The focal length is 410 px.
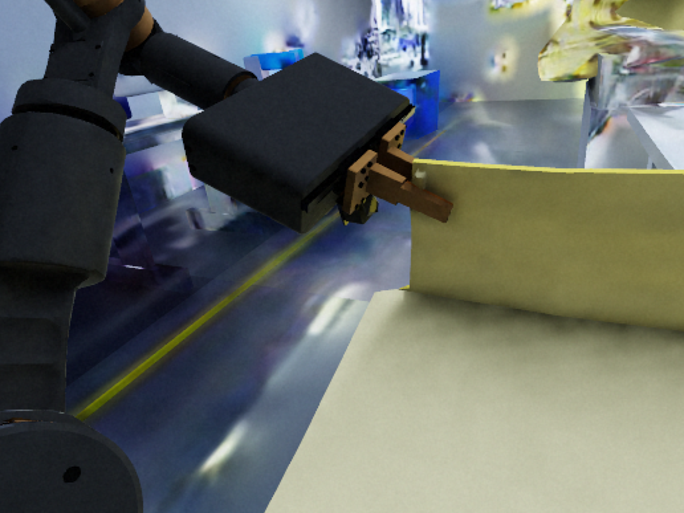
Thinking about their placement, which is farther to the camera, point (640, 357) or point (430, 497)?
point (640, 357)

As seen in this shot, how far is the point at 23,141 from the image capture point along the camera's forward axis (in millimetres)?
243

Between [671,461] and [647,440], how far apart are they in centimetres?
1.4

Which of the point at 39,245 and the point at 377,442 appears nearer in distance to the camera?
the point at 39,245

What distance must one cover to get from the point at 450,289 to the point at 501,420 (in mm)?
107

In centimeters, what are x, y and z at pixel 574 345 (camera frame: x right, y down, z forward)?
(16.6, 6.2, 27.6)

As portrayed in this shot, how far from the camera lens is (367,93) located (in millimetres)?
299

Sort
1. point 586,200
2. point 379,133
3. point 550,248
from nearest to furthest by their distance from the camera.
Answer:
point 586,200
point 550,248
point 379,133

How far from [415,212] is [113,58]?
23.0 cm

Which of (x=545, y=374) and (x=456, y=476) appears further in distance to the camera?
(x=545, y=374)

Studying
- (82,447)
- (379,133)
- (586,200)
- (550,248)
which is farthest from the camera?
(379,133)

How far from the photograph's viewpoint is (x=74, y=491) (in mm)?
140

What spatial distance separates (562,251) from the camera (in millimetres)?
253

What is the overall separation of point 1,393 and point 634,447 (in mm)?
326

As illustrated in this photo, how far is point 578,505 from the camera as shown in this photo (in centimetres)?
21.0

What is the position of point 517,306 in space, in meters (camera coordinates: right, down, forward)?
(0.139, 0.038, 0.308)

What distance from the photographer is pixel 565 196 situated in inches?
8.87

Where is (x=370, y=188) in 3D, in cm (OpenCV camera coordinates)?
(2.2, -4.7, 27.8)

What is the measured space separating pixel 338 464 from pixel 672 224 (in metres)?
0.239

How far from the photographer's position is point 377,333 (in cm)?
32.5

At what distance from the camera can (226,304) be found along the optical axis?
2.035 meters

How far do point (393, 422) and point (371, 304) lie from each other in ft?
0.341

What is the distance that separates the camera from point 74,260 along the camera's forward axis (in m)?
0.241
